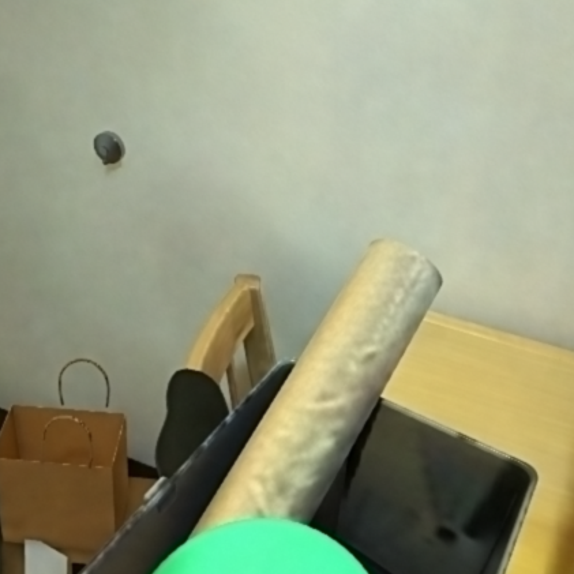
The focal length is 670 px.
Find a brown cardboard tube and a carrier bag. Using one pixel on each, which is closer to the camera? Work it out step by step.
Brown cardboard tube: at (306, 449), depth ≈ 30.6 cm
Carrier bag: at (82, 476), depth ≈ 111.4 cm
Comparison: 30.6 < 111.4
Answer: brown cardboard tube
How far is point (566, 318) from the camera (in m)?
0.95
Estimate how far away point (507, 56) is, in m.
0.80
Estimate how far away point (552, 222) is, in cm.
88.4
